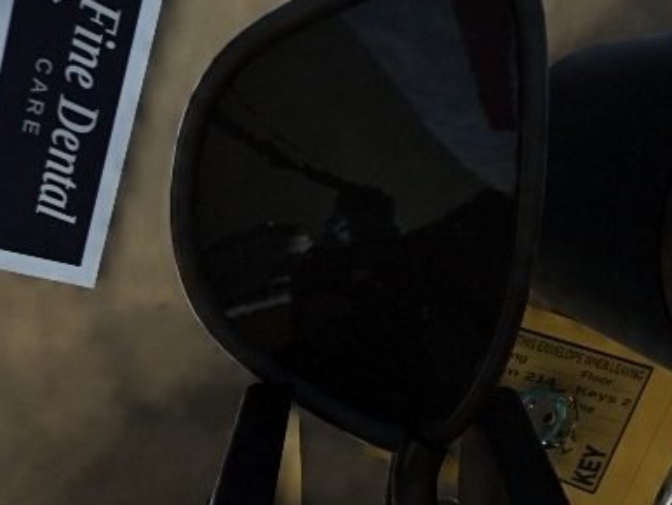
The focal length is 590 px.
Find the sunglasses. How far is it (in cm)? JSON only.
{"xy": [390, 107], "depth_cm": 7.1}
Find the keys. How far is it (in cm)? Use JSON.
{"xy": [551, 401], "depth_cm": 21.4}
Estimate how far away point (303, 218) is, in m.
0.074
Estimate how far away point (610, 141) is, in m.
0.134
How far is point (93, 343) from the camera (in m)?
0.172
